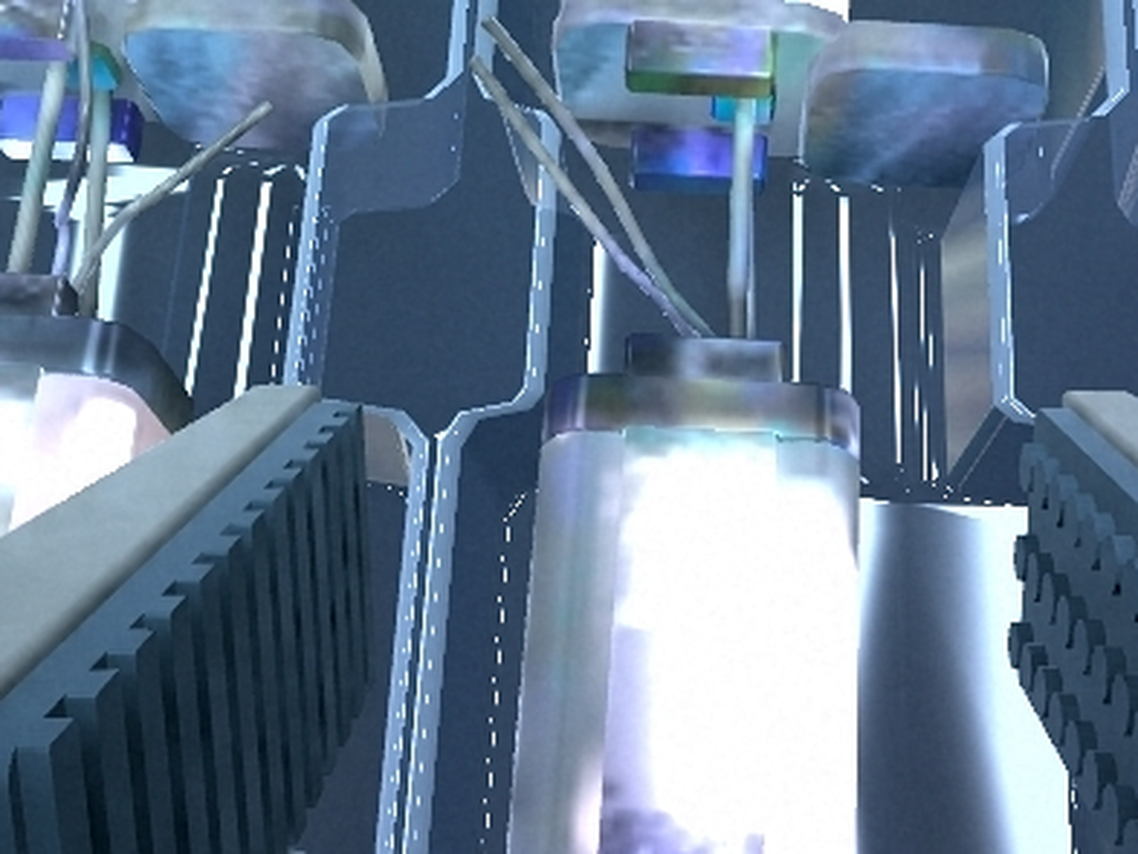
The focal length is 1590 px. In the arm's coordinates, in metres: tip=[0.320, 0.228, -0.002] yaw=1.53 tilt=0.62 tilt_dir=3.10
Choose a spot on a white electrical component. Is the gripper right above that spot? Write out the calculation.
White electrical component: at (751, 609)
Where the gripper would land: (690, 579)
Offset right in the image ≈ 0.004 m
Offset up in the image ≈ -0.002 m
Image right, in the arm's axes = (cos(yaw), sin(yaw)) = (cos(1.53), sin(1.53)) = (0.041, 0.999)
Image up, in the arm's axes = (-sin(yaw), cos(yaw)) = (-0.999, 0.041)
Move = offset right × image right + offset up × image up = 0.004 × (0.041, 0.999) + (-0.002) × (-0.999, 0.041) = (0.002, 0.004) m
Target = tip + move = (0.320, 0.228) + (0.002, 0.004) = (0.322, 0.232) m
Distance to move = √(0.002² + 0.004²) = 0.004 m
Lined up (within 0.02 m)? 0.004 < 0.02, so yes
